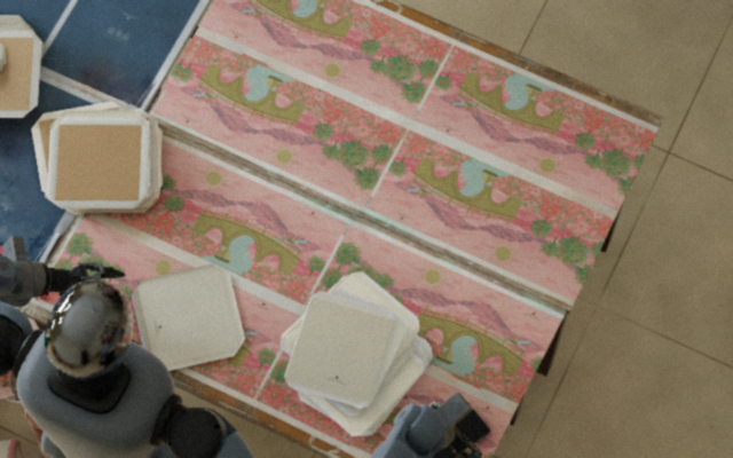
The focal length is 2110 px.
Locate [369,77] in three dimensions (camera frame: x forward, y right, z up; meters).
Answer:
(4.716, 0.006, 0.338)

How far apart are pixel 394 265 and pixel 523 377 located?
0.370 m

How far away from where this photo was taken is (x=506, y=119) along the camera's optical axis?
468.2cm

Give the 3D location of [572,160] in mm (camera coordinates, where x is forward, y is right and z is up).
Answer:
(4646, 452, 150)

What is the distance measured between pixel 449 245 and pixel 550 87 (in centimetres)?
44.7

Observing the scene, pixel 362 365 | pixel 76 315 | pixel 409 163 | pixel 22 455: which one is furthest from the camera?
pixel 22 455

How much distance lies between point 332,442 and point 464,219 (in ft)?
1.900

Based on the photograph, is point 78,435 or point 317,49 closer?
point 78,435

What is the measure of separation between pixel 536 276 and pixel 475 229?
16.8cm

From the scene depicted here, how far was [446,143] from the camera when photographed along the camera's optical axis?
4.656m

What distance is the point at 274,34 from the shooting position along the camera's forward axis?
475.3 centimetres

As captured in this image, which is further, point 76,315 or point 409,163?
point 409,163

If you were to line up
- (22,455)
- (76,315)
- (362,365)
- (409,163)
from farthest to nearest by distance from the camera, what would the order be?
1. (22,455)
2. (409,163)
3. (362,365)
4. (76,315)

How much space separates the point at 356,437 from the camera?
4.391m

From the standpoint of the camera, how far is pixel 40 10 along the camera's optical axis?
4766 mm

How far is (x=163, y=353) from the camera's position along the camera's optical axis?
175.29 inches

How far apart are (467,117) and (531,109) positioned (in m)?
0.144

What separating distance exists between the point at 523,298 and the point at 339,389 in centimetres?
47.8

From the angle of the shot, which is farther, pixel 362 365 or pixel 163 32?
pixel 163 32

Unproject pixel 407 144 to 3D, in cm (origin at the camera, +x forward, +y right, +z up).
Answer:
(465.4, 8.9, 18.5)

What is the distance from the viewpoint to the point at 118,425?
3.752 metres

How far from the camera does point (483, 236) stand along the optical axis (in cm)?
457.2

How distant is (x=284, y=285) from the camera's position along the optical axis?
4.520 m
